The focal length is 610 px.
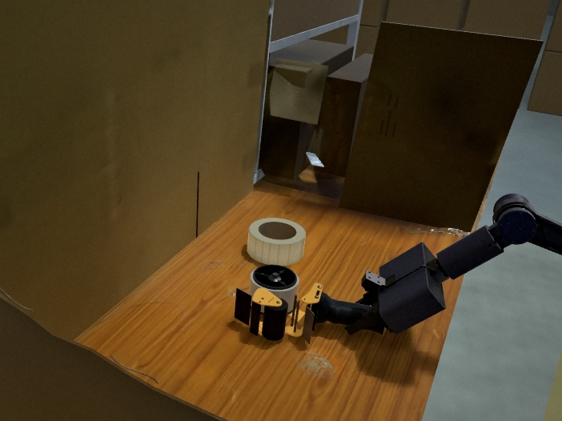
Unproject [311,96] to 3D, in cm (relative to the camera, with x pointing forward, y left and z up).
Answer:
(146.6, -7.1, 26.8)

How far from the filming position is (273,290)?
1.006 metres

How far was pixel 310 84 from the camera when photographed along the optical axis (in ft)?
4.858

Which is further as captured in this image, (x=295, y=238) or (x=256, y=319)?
(x=295, y=238)

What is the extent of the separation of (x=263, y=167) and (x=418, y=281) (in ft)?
2.489

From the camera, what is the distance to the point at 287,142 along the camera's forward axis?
1545mm

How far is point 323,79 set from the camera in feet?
4.866

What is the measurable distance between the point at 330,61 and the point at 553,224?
85.5 centimetres

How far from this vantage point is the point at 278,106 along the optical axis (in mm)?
1437

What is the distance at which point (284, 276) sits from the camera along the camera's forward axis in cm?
107.7

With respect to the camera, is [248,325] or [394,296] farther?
[248,325]

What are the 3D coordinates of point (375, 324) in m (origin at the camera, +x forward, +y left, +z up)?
(0.966, -0.148, -0.180)

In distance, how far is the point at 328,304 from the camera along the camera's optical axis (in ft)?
3.254

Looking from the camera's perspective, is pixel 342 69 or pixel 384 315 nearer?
pixel 384 315

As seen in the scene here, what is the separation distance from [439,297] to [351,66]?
3.017 feet

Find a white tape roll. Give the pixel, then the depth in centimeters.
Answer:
(272, 234), 126.1 centimeters

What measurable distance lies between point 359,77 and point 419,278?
78.0 centimetres

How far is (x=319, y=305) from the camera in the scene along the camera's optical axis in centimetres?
98.6
